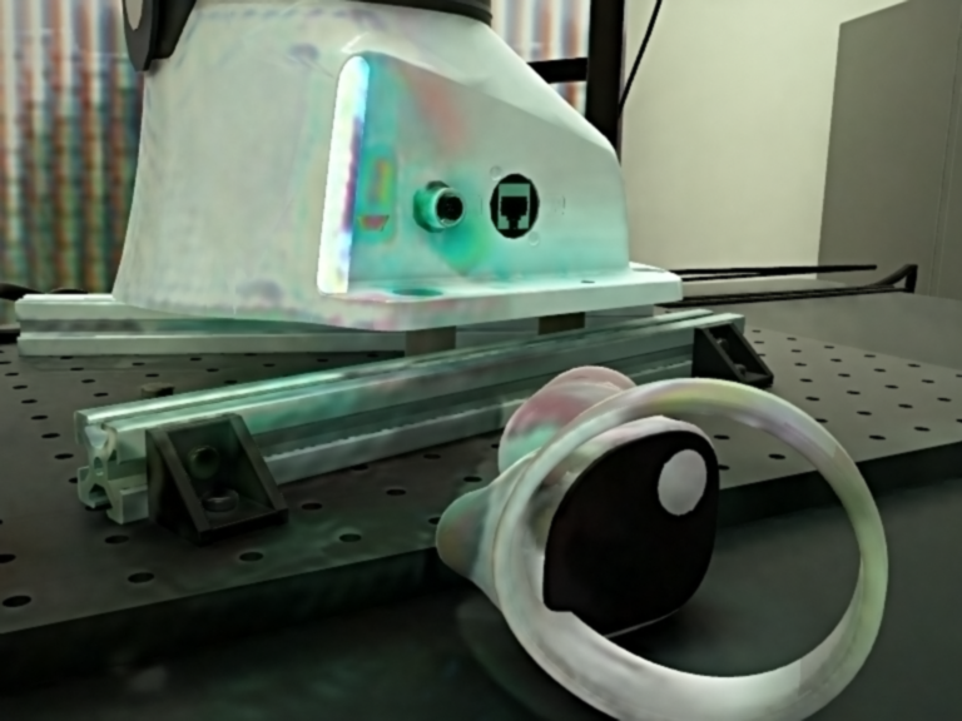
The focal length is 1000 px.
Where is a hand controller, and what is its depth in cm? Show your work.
Position in the image: (565, 552)
Endpoints: (577, 695), (786, 400)
Size in pixels = √((786 - 577)² + (695 - 400)²) = 362 px
True size ≈ 6.8 cm
Distance = focal length × true size / size in pixels = 1000 × 6.8 / 362 = 18.8 cm
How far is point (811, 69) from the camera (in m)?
1.798
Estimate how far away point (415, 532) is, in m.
0.256
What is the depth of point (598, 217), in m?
0.395
